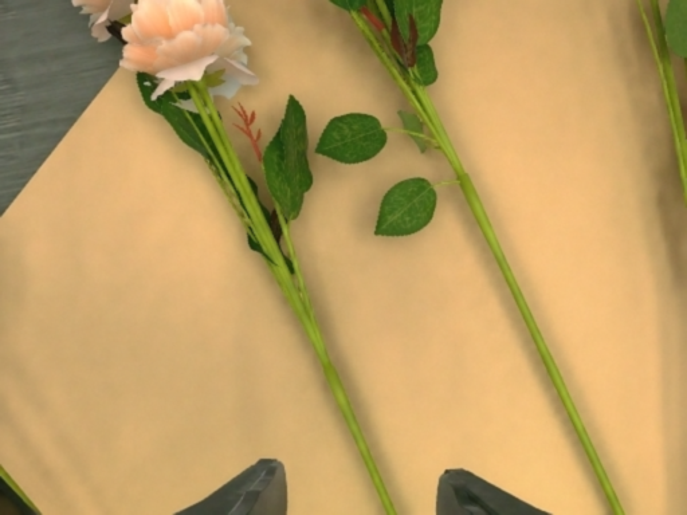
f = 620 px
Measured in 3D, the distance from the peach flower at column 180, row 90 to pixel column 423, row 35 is 11.5cm.
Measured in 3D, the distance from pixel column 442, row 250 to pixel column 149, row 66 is 15.9cm.
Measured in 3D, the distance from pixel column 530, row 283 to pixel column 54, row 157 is 24.0cm.
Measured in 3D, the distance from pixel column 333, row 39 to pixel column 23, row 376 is 22.1cm.
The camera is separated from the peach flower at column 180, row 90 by 29.2cm.
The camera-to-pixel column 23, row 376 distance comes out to 28.9cm.
